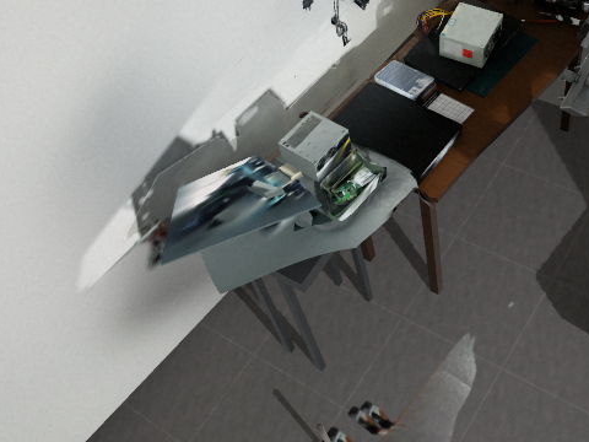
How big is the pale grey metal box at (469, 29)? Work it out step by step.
Physical span ≈ 17.9 cm
Edge pixels: (457, 60), (479, 7)
Span in the image = √((479 - 457)² + (60 - 7)²) = 57 px
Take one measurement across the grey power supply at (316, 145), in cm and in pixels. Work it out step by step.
Physical span ≈ 15.9 cm
Edge pixels: (293, 128), (338, 161)
Span in the image = √((338 - 293)² + (161 - 128)²) = 56 px
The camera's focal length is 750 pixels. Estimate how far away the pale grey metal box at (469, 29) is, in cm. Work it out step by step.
Depth = focal length × physical span / span in the image = 750 × 17.9 / 57 = 235.5 cm
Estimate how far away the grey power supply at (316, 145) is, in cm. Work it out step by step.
Depth = focal length × physical span / span in the image = 750 × 15.9 / 56 = 212.9 cm
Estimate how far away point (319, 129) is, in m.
2.107
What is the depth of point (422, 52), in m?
2.440
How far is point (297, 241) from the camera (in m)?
2.018
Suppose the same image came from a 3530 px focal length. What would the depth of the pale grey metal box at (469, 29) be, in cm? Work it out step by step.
Depth = focal length × physical span / span in the image = 3530 × 17.9 / 57 = 1108.5 cm
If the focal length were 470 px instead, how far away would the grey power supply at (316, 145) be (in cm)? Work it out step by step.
Depth = focal length × physical span / span in the image = 470 × 15.9 / 56 = 133.4 cm
